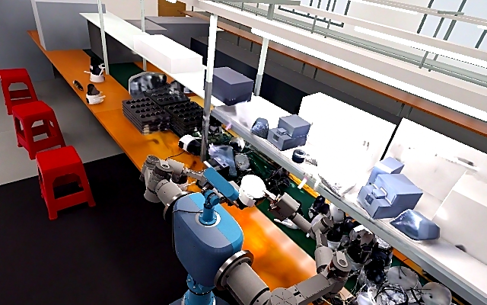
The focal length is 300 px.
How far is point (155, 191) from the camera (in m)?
1.32
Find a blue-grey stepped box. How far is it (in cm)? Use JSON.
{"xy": [392, 198], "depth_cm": 116.9}
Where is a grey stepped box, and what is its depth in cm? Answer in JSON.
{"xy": [297, 130], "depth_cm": 153.6}
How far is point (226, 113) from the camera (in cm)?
184.3
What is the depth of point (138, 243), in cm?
237.0
